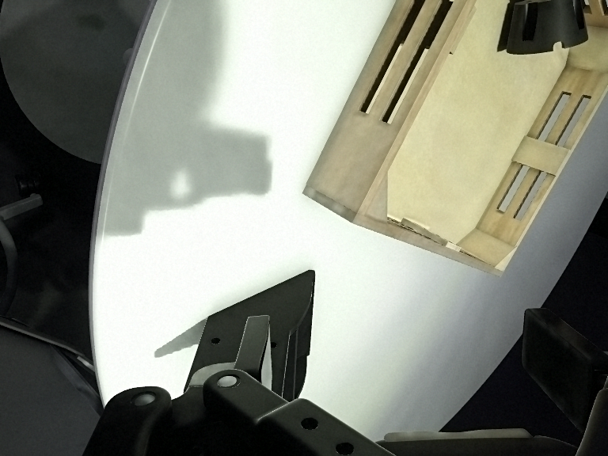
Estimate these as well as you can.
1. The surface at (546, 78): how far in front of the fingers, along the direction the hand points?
~36.3 cm
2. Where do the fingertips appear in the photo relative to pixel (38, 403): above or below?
above
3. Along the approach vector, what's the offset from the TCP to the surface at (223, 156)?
~11.9 cm
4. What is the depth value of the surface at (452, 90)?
~39.2 cm
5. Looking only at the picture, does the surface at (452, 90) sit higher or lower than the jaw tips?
higher
